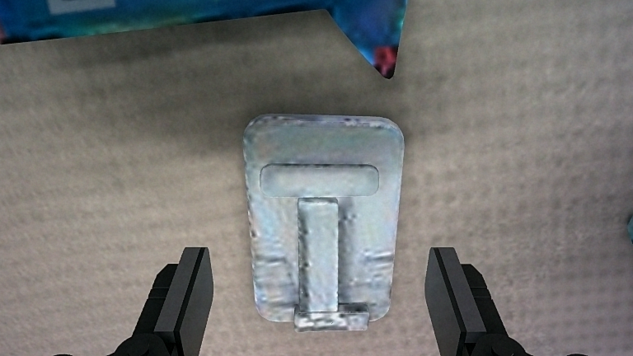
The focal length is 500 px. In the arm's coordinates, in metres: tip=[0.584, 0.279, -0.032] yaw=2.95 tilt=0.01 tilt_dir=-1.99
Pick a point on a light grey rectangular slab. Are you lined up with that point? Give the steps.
Light grey rectangular slab: pixel (291, 168)
Spot straight below the gripper: (318, 185)
Error right in the image ~ -0.012 m
Error up in the image ~ 0.008 m
Image right, in the arm's axes = (cos(yaw), sin(yaw)) = (cos(2.95), sin(2.95)) = (-0.982, 0.190)
Image up, in the arm's axes = (-sin(yaw), cos(yaw)) = (-0.190, -0.982)
Move = error right * image right + error up * image up = -0.012 * (-0.982, 0.190) + 0.008 * (-0.190, -0.982) = (0.010, -0.010) m
Target = tip + move = (0.584, 0.279) + (0.010, -0.010) = (0.594, 0.269) m
Distance to move = sqrt(0.010**2 + (-0.010)**2) = 0.014 m
Lined up (within 0.02 m)? 0.014 < 0.02, so yes
